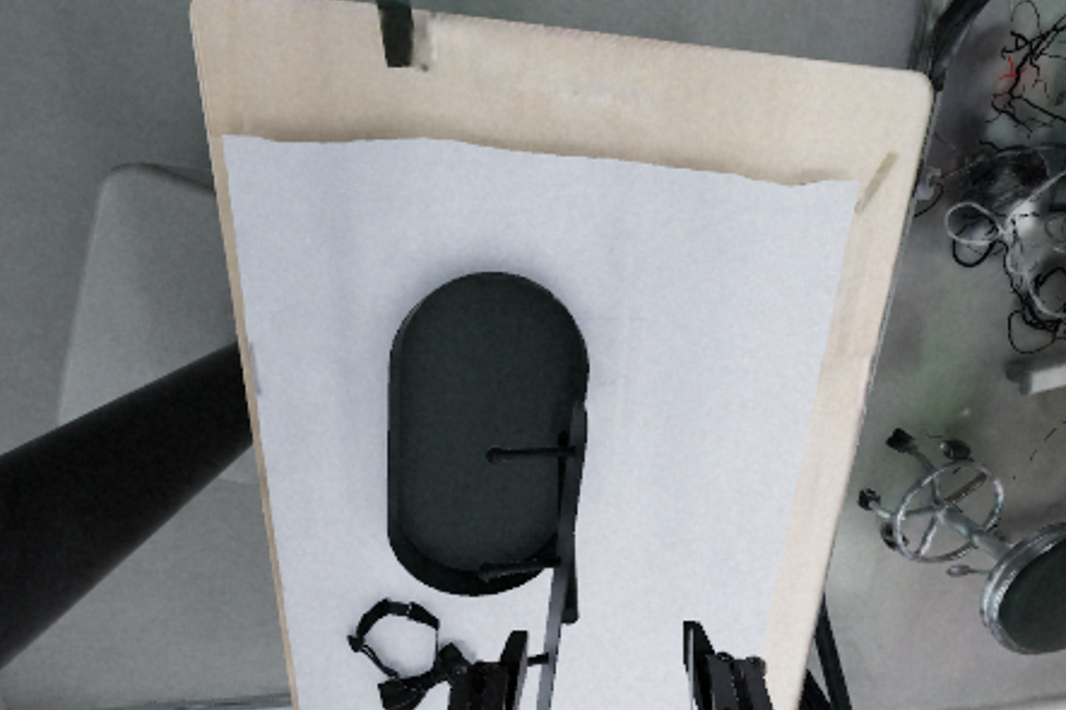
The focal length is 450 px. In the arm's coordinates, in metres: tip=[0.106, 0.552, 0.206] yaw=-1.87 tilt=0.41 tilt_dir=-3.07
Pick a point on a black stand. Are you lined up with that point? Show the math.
Black stand: at (518, 412)
Where the gripper would land: (558, 396)
Offset right in the picture ≈ -0.037 m
Offset up in the picture ≈ -0.013 m
Picture right, in the arm's axes = (cos(yaw), sin(yaw)) = (cos(-1.87), sin(-1.87)) = (-0.295, -0.956)
Picture up, in the arm's axes = (-sin(yaw), cos(yaw)) = (0.956, -0.295)
Move = offset right · picture right + offset up · picture up = -0.037 · (-0.295, -0.956) + (-0.013) · (0.956, -0.295) = (-0.002, 0.039) m
Goal = tip + move = (0.106, 0.552) + (-0.002, 0.039) = (0.104, 0.591) m
Length of the move = √((-0.002)² + 0.039²) = 0.039 m
Lined up (within 0.02 m)? 0.039 ≥ 0.02, so no
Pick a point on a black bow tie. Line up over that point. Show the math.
Black bow tie: at (417, 687)
Where the gripper would land: (558, 396)
Offset right in the picture ≈ -0.152 m
Offset up in the picture ≈ -0.307 m
Picture right, in the arm's axes = (cos(yaw), sin(yaw)) = (cos(-1.87), sin(-1.87)) = (-0.295, -0.956)
Picture up, in the arm's axes = (-sin(yaw), cos(yaw)) = (0.956, -0.295)
Move = offset right · picture right + offset up · picture up = -0.152 · (-0.295, -0.956) + (-0.307) · (0.956, -0.295) = (-0.249, 0.236) m
Goal = tip + move = (0.106, 0.552) + (-0.249, 0.236) = (-0.143, 0.788) m
Length of the move = √((-0.249)² + 0.236²) = 0.343 m
Already lined up (within 0.02 m)? 0.343 ≥ 0.02, so no
